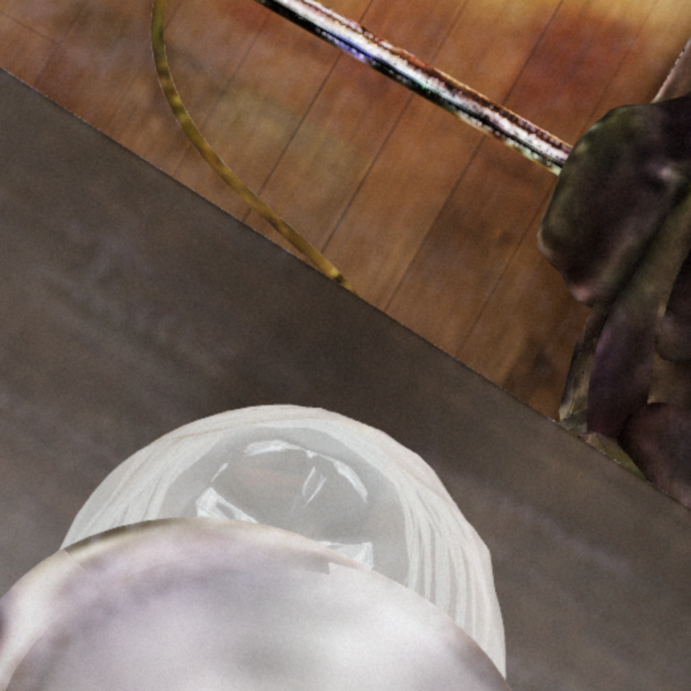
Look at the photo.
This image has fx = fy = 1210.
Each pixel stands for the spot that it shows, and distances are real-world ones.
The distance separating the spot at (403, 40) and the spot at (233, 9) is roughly 4.3 in.
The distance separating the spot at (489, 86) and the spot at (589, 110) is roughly 2.6 in.
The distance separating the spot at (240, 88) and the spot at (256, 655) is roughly 27.0 in.
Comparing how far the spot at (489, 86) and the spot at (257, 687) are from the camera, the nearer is the spot at (257, 687).
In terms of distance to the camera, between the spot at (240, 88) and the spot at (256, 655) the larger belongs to the spot at (240, 88).
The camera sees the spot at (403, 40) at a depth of 30.0 in.
